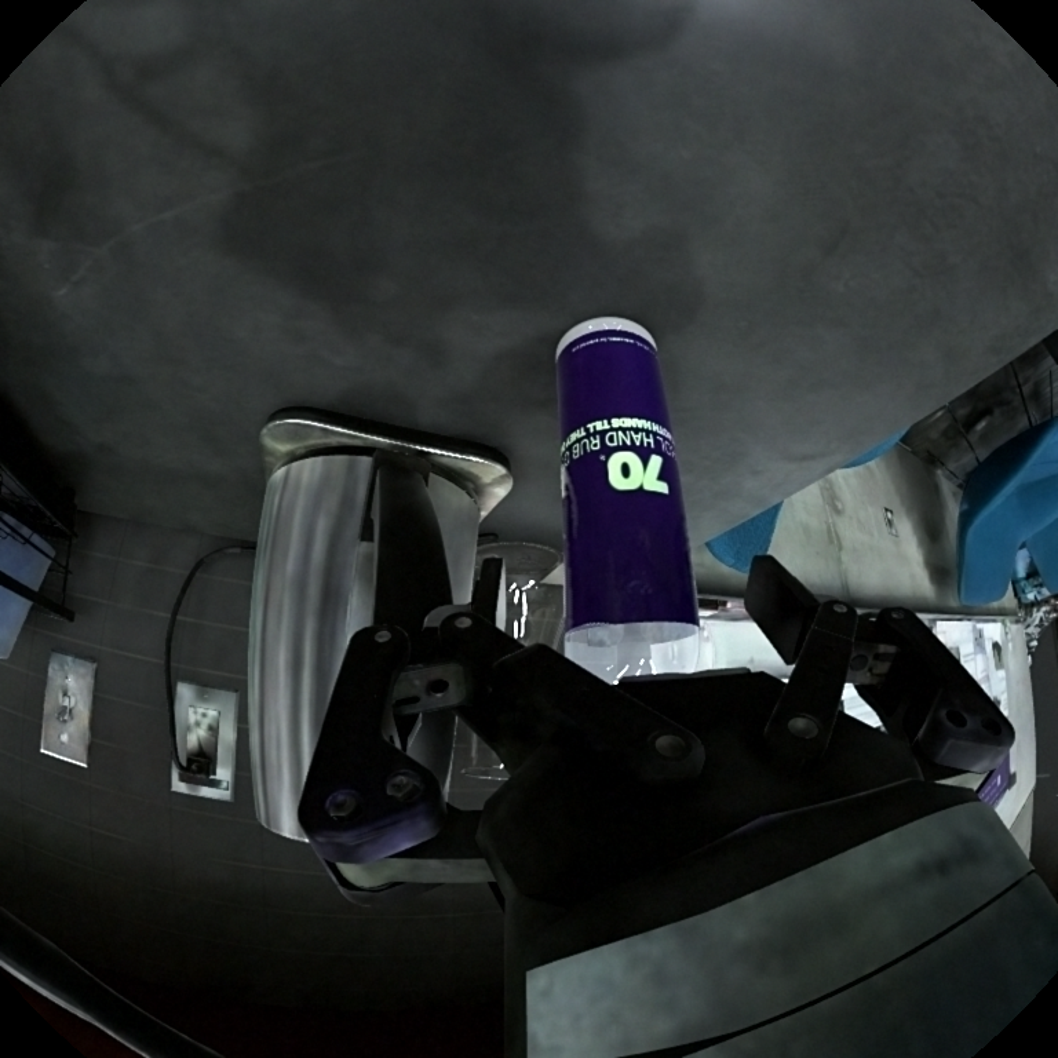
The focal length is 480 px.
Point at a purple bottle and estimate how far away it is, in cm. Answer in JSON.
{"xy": [631, 606], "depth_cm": 14.0}
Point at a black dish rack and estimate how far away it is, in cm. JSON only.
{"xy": [61, 613], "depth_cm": 27.7}
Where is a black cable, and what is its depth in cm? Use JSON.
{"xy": [210, 555], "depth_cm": 40.0}
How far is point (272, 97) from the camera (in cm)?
9.0
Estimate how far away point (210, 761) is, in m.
0.338
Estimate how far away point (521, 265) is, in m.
0.167
